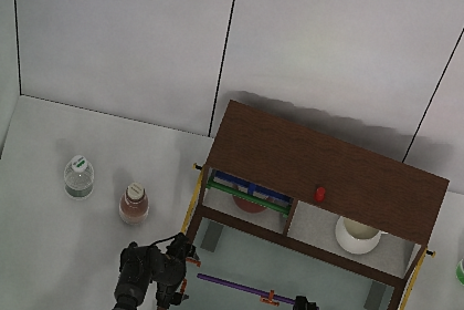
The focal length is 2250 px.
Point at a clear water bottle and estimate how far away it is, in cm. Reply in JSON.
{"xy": [76, 184], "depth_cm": 455.8}
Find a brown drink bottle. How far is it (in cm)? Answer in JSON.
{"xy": [138, 198], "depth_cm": 452.9}
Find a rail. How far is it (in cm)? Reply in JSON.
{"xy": [238, 286], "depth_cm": 448.9}
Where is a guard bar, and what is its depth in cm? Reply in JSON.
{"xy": [224, 187], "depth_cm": 450.3}
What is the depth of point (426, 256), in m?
4.718
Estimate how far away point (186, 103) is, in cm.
458.2
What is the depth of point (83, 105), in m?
4.719
